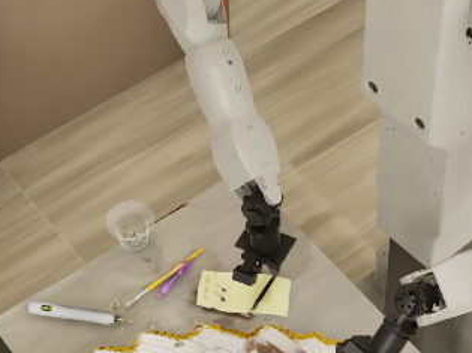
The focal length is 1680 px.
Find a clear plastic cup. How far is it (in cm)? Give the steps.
Pixel: (122, 217)
Endpoints: (115, 206), (148, 239)
Span in pixels = sqrt((148 - 115)^2 + (239 - 206)^2) = 47 px
Actual span ≈ 9.6 cm
Distance = focal length * actual span / span in pixels = 1680 * 9.6 / 47 = 343.1 cm
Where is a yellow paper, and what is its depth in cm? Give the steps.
Pixel: (277, 301)
Endpoints: (197, 289), (289, 296)
Span in pixels = sqrt((289 - 197)^2 + (296 - 289)^2) = 92 px
Actual span ≈ 18.3 cm
Distance = focal length * actual span / span in pixels = 1680 * 18.3 / 92 = 334.2 cm
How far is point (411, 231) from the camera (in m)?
3.402
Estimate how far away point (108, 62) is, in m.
4.659
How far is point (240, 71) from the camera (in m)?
3.174
